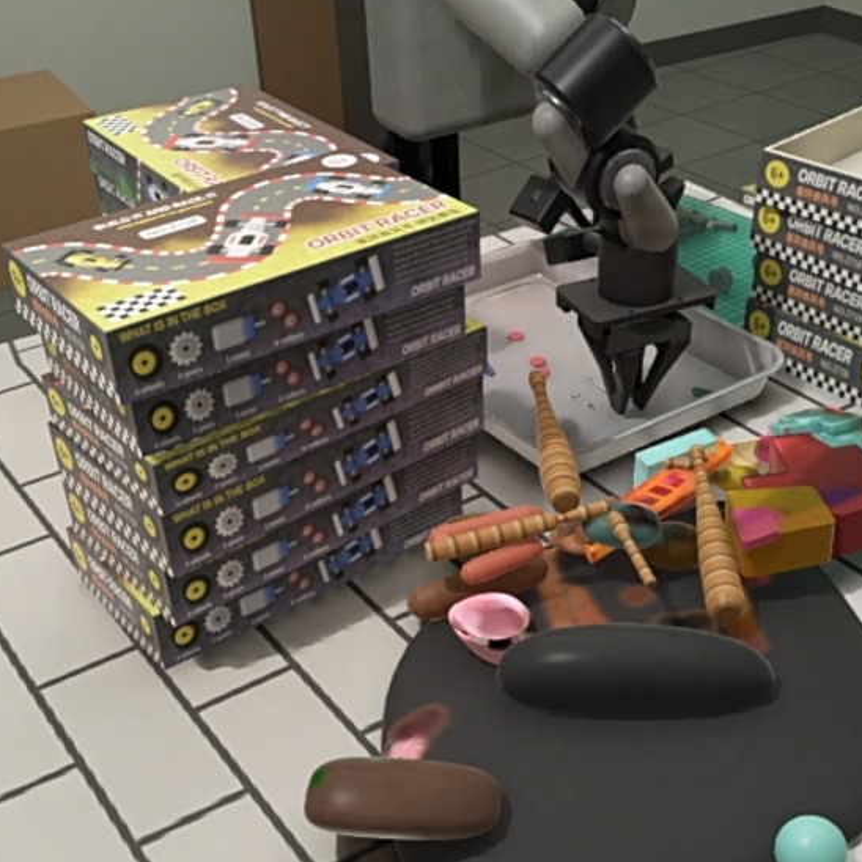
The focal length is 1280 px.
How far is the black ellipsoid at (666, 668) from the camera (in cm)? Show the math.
Physical size ≈ 15.2 cm
Edges: (497, 668), (771, 668)
Apparent size = 771 - 497 = 274 px
Depth = focal length × physical size / apparent size = 1280 × 15.2 / 274 = 71.0 cm
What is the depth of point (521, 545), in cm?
78.1
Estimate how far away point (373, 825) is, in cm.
61.2
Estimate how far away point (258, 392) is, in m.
0.703
